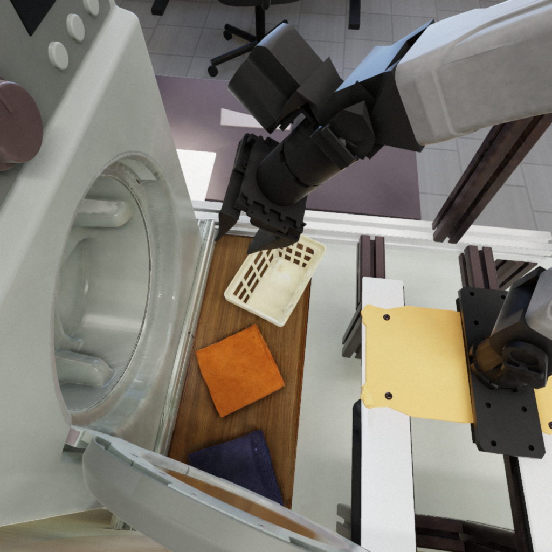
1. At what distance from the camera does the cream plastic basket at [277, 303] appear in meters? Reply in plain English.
That's 0.610 meters.
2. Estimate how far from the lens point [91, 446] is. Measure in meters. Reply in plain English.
Somewhere near 0.253 meters.
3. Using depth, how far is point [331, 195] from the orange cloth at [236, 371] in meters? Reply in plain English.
The distance is about 0.501 meters.
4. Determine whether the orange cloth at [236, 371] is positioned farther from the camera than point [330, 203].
nope
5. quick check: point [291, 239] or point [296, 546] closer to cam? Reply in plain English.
It's point [296, 546].
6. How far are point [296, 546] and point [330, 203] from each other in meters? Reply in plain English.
Straight line: 0.755 meters.
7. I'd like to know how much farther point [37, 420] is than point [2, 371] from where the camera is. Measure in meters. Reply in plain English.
It's 0.034 meters deeper.
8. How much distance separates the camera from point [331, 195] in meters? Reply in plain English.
Depth: 0.883 meters.
